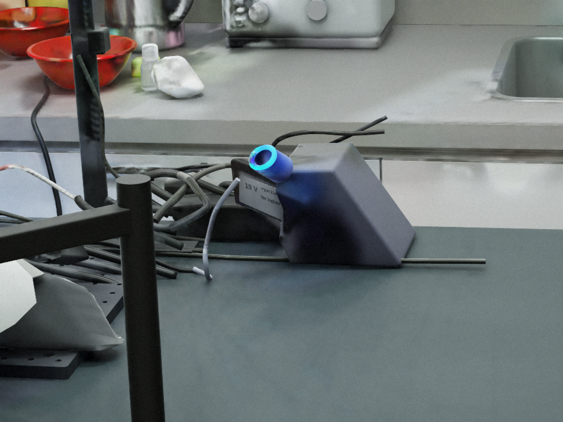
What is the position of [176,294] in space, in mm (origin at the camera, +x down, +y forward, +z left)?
(84, 1875, 105)

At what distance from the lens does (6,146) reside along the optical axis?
2754mm

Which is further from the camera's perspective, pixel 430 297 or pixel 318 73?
pixel 318 73

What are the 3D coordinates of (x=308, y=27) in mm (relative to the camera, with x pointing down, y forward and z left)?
(-296, 3020, -43)

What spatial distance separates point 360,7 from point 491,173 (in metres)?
0.49

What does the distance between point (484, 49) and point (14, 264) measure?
1.50 metres

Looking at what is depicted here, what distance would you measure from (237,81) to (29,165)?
0.35 metres

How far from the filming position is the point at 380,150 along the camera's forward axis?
263.9 cm

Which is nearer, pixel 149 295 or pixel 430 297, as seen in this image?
pixel 149 295

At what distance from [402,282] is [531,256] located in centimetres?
15.3

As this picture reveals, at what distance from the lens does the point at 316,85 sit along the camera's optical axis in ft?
9.24

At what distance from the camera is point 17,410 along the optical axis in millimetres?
1612

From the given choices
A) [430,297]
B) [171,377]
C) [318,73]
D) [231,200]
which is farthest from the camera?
[318,73]

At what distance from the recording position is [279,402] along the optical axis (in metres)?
1.61

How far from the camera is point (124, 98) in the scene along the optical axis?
278.5 cm

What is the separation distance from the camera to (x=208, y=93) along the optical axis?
2.80m

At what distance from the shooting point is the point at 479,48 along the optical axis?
9.838ft
